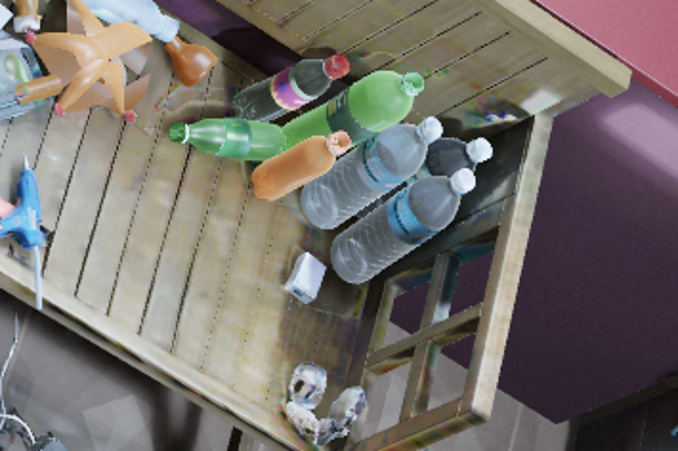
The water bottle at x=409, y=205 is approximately 0.07m in width.
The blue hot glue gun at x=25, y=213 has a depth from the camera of 4.55m.
